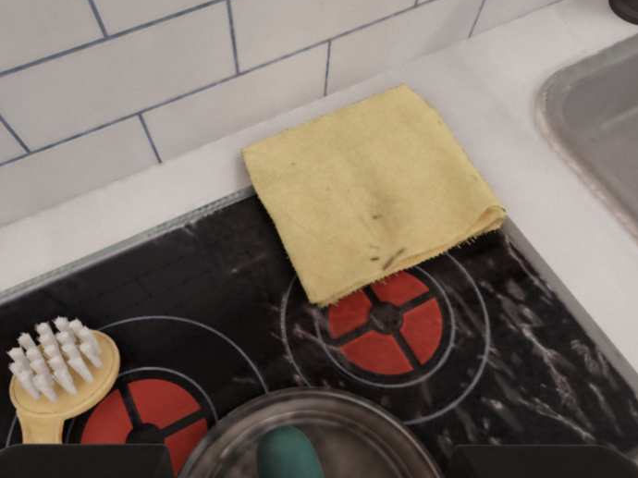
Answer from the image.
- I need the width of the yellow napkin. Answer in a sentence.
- To fit around the yellow napkin, the fingers should spread 10.4 cm.
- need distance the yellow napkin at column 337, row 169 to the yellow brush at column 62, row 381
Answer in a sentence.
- Measured in 3D, the distance from the yellow napkin at column 337, row 169 to the yellow brush at column 62, row 381 is 15.0 cm.
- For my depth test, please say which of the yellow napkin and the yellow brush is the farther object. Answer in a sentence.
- Between the yellow brush and the yellow napkin, the one that lies farther from the camera is the yellow napkin.
